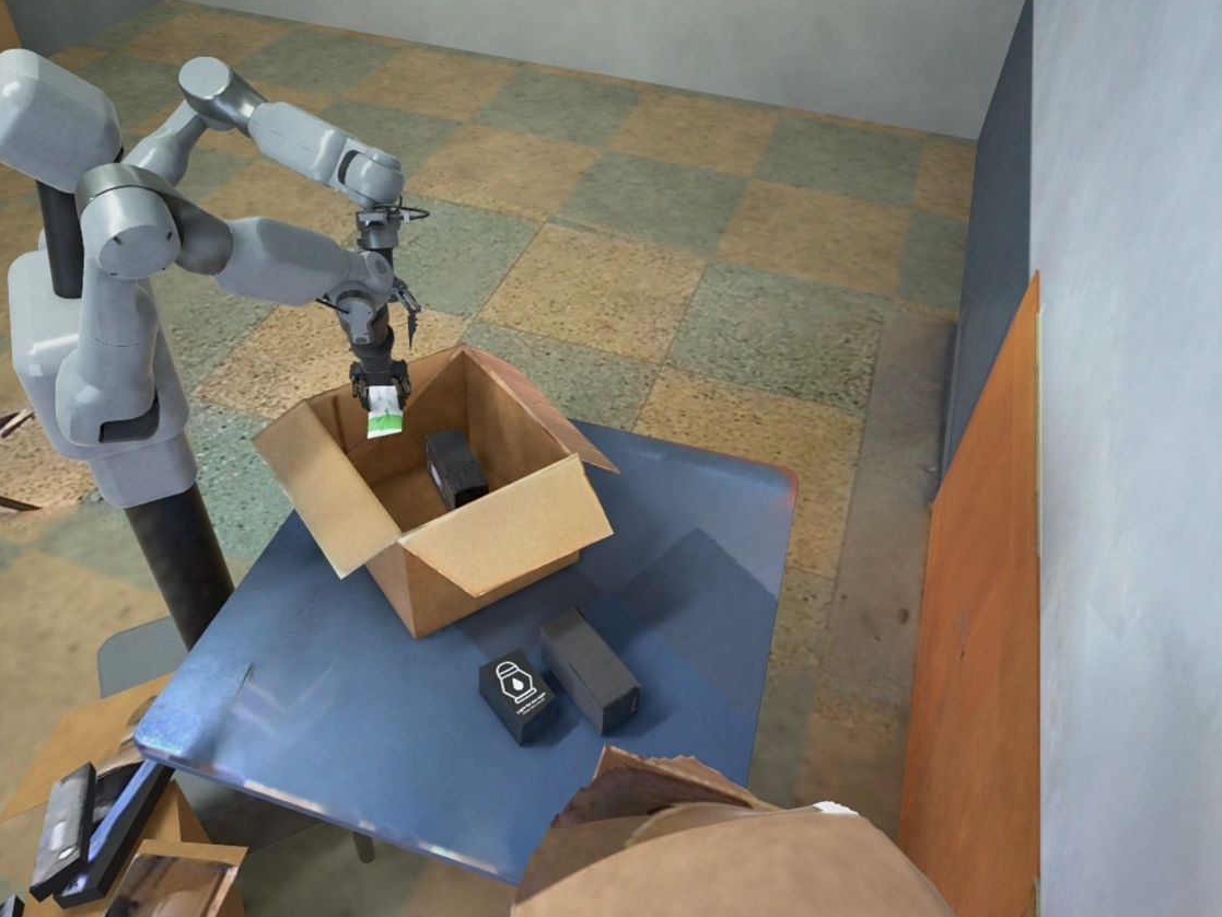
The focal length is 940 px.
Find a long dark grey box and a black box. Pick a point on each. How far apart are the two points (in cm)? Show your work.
Long dark grey box: pixel (606, 678), depth ≈ 151.4 cm
Black box: pixel (533, 697), depth ≈ 150.5 cm
Offset across the image ≈ 12.1 cm
Depth offset = 151.4 - 150.5 = 0.9 cm
Total distance = sqrt(offset across the image^2 + depth offset^2) = sqrt(12.1^2 + 0.9^2) = 12.1 cm
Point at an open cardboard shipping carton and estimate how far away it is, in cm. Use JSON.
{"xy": [514, 531], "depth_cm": 151.3}
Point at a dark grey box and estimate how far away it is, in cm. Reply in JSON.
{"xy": [461, 482], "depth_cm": 180.0}
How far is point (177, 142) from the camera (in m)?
1.611
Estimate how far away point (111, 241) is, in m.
0.998
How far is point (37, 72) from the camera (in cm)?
113.9
